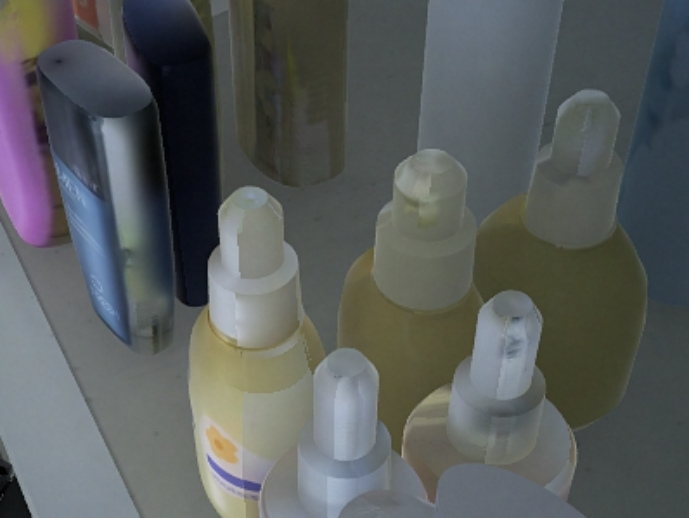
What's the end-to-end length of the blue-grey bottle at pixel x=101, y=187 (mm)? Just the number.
113

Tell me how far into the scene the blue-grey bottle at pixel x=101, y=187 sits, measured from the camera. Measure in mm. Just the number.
368

